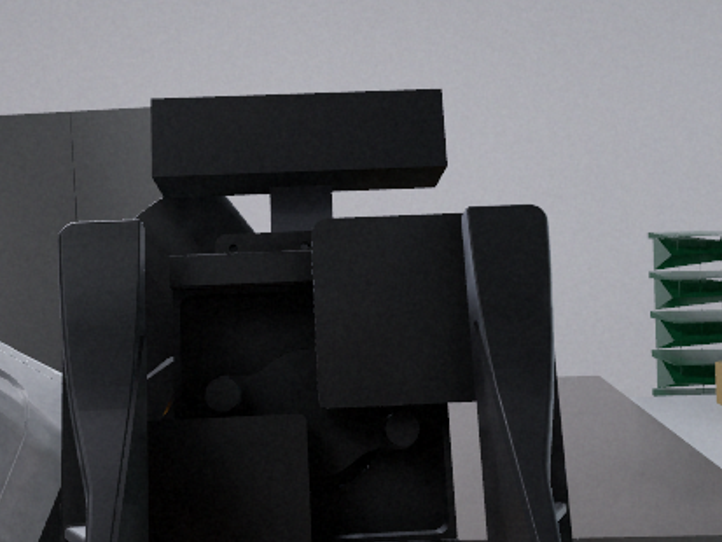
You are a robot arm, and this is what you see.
How far back from the lens is the point at (219, 306)? I need it in cm. Round it. Tell me briefly.
Approximately 25 centimeters.
What distance is the point at (305, 352) from the camera at? I need it in cm. Round it. Tell me briefly.
24 centimeters, roughly.
I'd like the distance from the camera to the point at (222, 506). I need it in cm. Round it. Answer in a sentence.
I'd estimate 22 centimeters.
Can you tell how far the point at (175, 479) is from the camera? I need it in cm. Round it. Tell me briefly.
22 centimeters.
Give me the range from the camera to the point at (548, 268). I need it in cm. Round it. Answer in a sentence.
The point at (548, 268) sits about 22 centimeters away.
What's the depth of the point at (79, 264) in this frame? I need it in cm. Round it. Answer in a sentence.
Its depth is about 21 centimeters.
